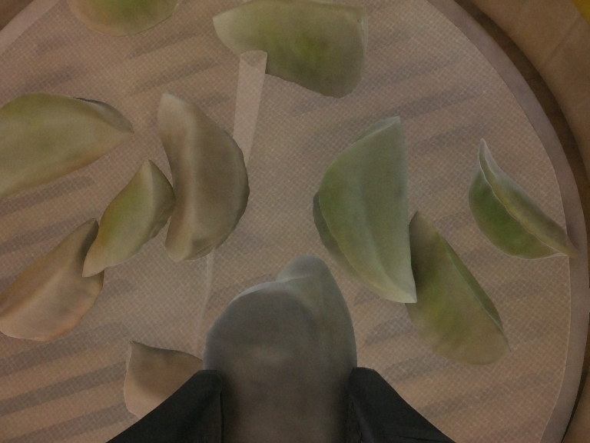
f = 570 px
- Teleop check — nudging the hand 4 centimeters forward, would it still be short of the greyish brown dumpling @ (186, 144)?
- yes
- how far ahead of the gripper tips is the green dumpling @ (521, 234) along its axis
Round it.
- 0.06 meters
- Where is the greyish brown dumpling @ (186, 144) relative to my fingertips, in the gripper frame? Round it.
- left: 0.03 meters, then up: 0.05 meters, then forward: 0.08 meters
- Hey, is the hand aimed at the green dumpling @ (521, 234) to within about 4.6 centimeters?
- no
